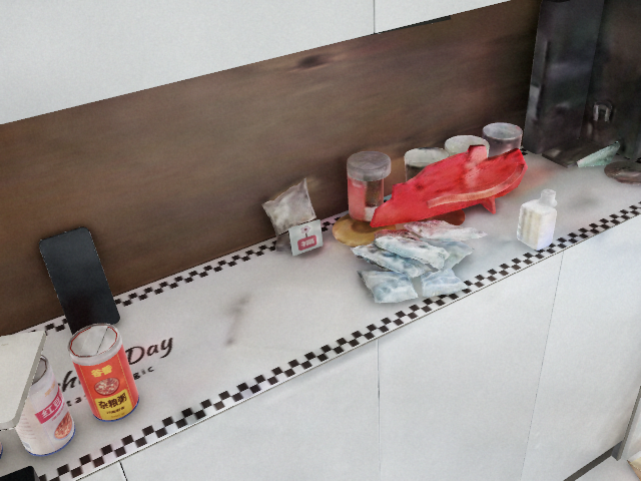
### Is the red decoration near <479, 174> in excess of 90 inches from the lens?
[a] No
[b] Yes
[a] No

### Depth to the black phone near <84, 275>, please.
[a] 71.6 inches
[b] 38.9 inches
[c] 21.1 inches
[b] 38.9 inches

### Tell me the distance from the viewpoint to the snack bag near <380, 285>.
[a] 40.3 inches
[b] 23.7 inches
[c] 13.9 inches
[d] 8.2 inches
[a] 40.3 inches

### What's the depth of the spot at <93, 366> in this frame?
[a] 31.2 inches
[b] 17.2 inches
[a] 31.2 inches

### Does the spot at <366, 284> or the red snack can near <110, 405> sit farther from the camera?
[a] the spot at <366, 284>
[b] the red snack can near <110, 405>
[a] the spot at <366, 284>

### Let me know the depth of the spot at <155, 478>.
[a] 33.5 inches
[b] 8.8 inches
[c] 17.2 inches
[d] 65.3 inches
[a] 33.5 inches

